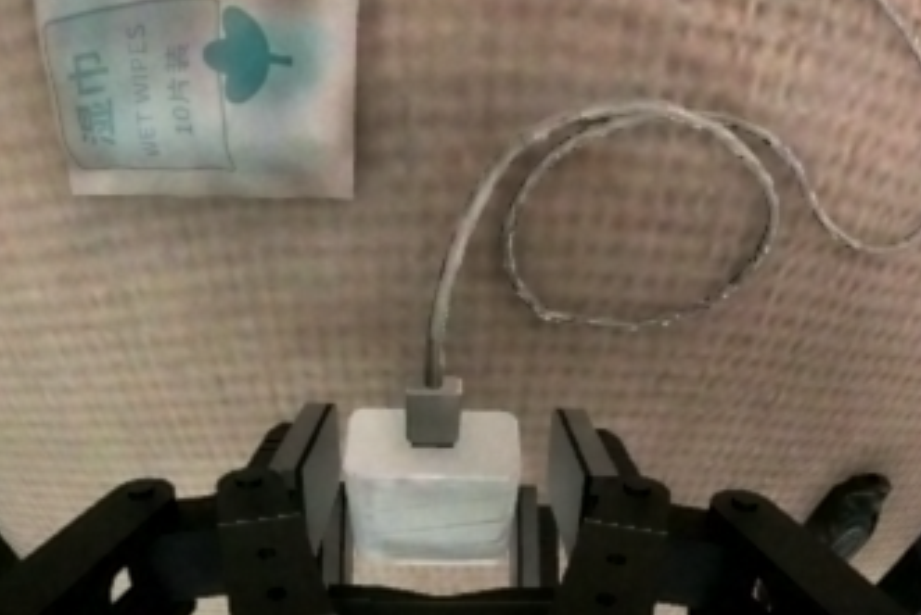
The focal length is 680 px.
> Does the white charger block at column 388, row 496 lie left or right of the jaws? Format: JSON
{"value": "left"}
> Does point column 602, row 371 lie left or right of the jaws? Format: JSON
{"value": "right"}
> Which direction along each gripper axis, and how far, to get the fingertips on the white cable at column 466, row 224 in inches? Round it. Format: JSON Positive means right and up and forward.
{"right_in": 0, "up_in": 2, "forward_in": 1}
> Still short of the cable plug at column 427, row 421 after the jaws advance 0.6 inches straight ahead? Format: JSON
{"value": true}
